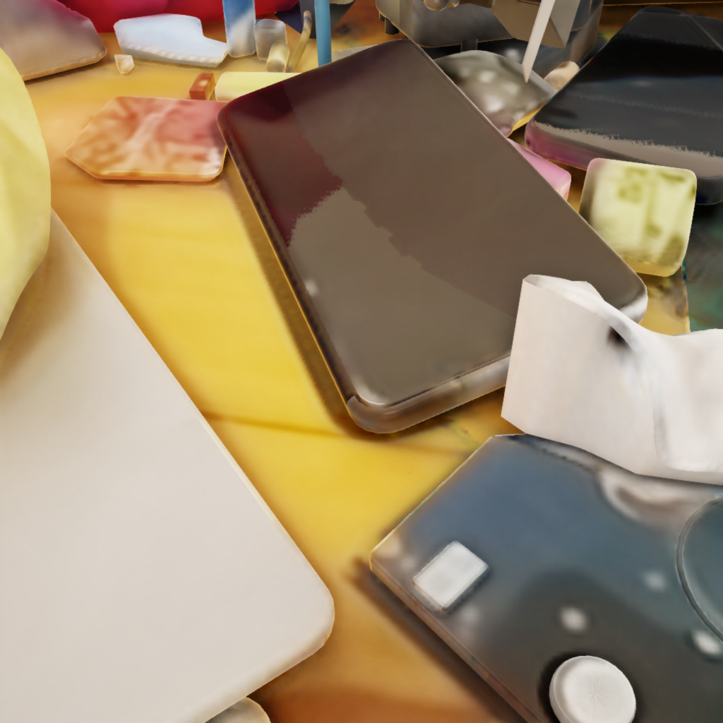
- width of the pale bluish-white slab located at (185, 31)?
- 0.8 inches
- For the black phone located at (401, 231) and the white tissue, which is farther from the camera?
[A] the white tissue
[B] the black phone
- [B]
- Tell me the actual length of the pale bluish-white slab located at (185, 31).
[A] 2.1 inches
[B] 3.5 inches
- [A]
